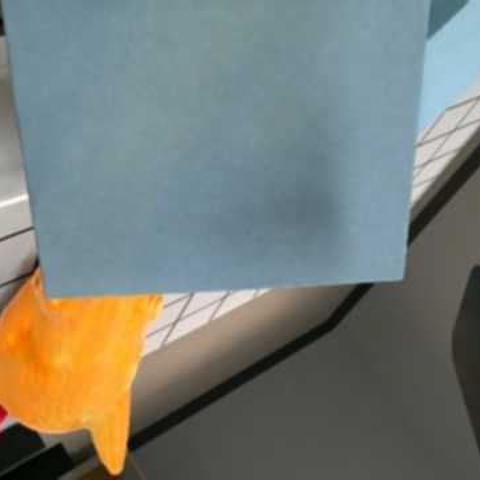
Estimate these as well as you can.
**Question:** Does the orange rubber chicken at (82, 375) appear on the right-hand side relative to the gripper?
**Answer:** No.

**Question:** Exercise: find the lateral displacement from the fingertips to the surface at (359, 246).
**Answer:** My estimate is 1.2 inches to the right.

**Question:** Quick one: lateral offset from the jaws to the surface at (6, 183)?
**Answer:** It comes to 2.0 inches to the left.

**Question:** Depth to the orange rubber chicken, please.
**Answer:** The camera is 13.6 inches from the orange rubber chicken.

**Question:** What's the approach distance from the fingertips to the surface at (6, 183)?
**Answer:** Approx. 2.6 inches.

